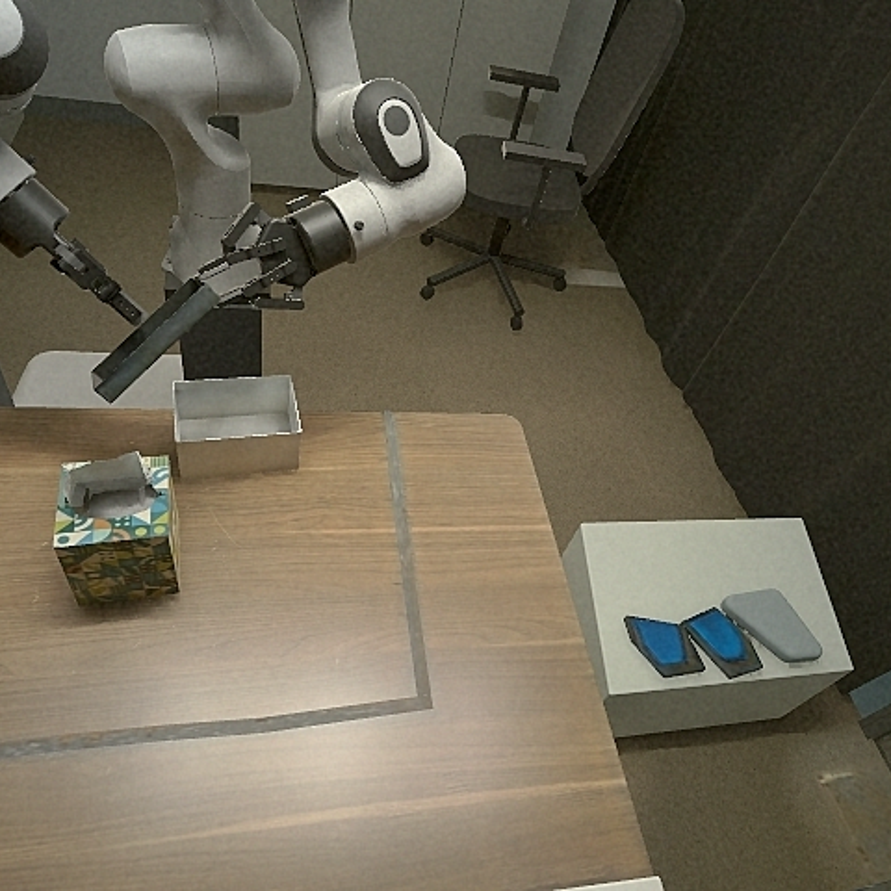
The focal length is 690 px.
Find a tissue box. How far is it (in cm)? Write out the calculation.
Location: (136, 544)
Opposite edges: (54, 536), (178, 526)
Apparent size = sqrt((178 - 54)**2 + (536 - 526)**2) = 124 px
Real size ~ 13.3 cm
Depth = focal length * real size / apparent size = 690 * 13.3 / 124 = 74.0 cm
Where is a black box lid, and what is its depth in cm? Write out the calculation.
Location: (164, 327)
Opposite edges: (96, 392), (209, 284)
Apparent size = sqrt((209 - 96)**2 + (392 - 284)**2) = 156 px
Real size ~ 16.1 cm
Depth = focal length * real size / apparent size = 690 * 16.1 / 156 = 71.2 cm
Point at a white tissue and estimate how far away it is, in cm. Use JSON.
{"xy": [106, 472], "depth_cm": 73.6}
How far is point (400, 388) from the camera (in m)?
2.38
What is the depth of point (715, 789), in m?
1.68
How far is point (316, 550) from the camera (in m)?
0.91
